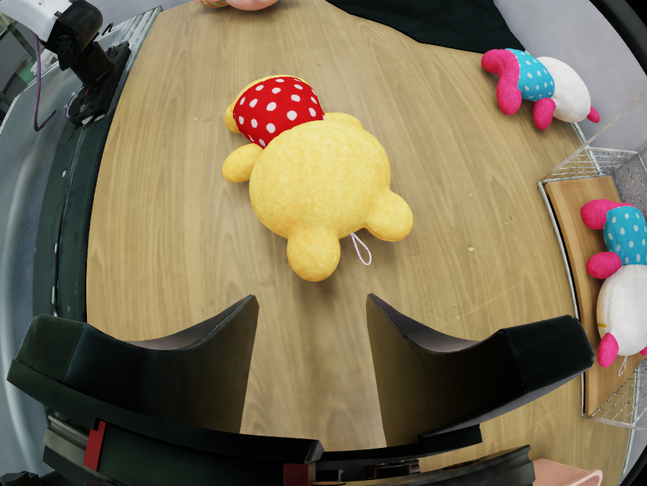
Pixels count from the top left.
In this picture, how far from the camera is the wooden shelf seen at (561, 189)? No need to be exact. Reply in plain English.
The camera is 23 cm from the wooden shelf seen at (561, 189).
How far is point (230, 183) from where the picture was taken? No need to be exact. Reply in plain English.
Somewhere near 25 cm.
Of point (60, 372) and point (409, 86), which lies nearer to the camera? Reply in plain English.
Point (60, 372) sits closer.
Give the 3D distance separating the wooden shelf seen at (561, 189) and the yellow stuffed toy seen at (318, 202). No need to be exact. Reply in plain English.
My estimate is 29 cm.
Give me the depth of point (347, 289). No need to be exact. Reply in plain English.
23 cm or so.
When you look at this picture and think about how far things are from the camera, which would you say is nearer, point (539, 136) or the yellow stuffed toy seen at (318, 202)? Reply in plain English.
The yellow stuffed toy seen at (318, 202) is closest.
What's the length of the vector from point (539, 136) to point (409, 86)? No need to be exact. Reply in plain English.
Approximately 20 cm.
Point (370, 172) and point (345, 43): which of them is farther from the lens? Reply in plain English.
Point (345, 43) is the more distant one.
